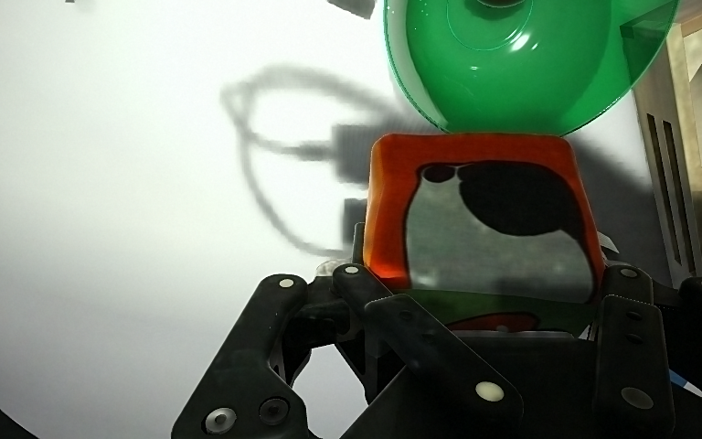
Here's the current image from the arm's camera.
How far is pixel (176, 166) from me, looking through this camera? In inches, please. I'd estimate 14.3 in.
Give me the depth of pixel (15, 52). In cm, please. 32.5 cm, roughly.
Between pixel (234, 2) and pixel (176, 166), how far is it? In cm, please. approx 14.6 cm
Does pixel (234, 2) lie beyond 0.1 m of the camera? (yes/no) Yes.
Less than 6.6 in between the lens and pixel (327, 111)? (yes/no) No.
